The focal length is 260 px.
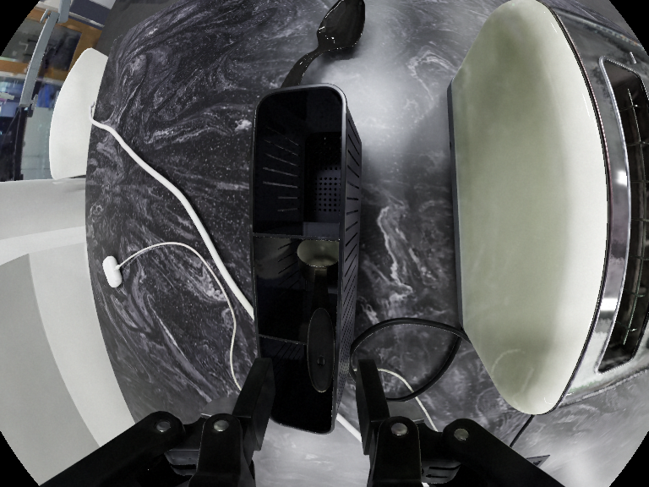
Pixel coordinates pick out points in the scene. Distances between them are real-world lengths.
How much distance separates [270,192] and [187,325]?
290 millimetres

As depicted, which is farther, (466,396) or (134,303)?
(134,303)

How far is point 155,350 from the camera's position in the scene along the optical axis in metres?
0.39

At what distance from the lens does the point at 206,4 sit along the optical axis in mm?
256

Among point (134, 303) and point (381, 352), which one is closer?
point (381, 352)

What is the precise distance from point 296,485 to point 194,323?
0.40 m

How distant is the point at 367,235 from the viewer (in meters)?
0.25

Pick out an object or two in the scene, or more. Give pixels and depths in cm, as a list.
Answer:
- white charger (115, 281): 36.8 cm
- black utensil (344, 14): 20.2 cm
- thick white power cable (242, 300): 29.3 cm
- black power cord (416, 320): 22.9 cm

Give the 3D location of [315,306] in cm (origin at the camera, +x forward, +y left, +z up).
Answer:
(17.9, 0.6, -4.5)

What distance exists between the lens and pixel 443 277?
238 mm

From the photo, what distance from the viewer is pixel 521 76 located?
75mm

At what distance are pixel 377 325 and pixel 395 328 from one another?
0.117 ft

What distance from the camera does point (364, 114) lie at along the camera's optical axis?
0.766 feet

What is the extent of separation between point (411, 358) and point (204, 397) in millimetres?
362

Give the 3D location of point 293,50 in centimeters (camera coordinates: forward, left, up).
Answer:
(23.9, 3.6, 22.4)

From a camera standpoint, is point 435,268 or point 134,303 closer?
point 435,268

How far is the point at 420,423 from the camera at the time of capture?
0.213 ft

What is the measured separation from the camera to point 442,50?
0.650 feet
